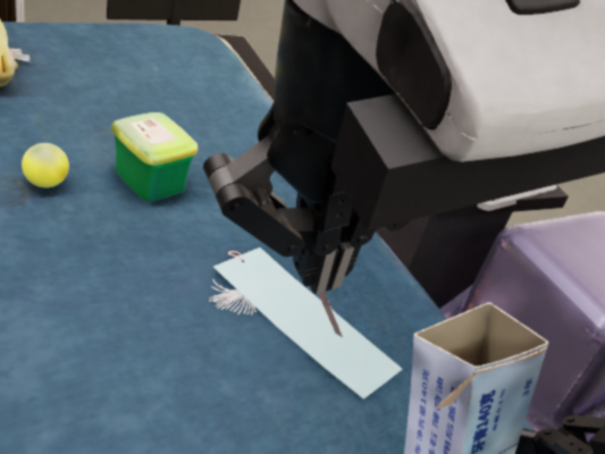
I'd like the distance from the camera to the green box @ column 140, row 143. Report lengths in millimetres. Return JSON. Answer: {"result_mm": 787}
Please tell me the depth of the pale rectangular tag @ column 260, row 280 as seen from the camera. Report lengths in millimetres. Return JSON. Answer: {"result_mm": 752}
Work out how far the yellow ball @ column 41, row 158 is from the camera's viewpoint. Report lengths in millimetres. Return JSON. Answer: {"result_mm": 767}
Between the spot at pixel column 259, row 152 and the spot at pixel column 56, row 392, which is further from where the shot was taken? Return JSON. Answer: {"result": "spot at pixel column 56, row 392"}
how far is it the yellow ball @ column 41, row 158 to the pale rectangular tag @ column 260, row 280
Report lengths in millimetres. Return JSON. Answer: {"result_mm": 274}
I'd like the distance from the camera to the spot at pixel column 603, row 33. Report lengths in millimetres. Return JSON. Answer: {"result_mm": 180}
